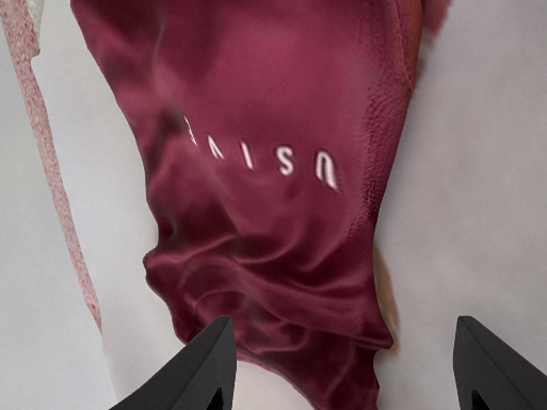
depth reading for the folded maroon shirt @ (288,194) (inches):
6.4
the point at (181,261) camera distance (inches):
10.0
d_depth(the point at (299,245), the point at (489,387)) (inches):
3.4
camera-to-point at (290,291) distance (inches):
7.3
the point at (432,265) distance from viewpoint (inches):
5.8
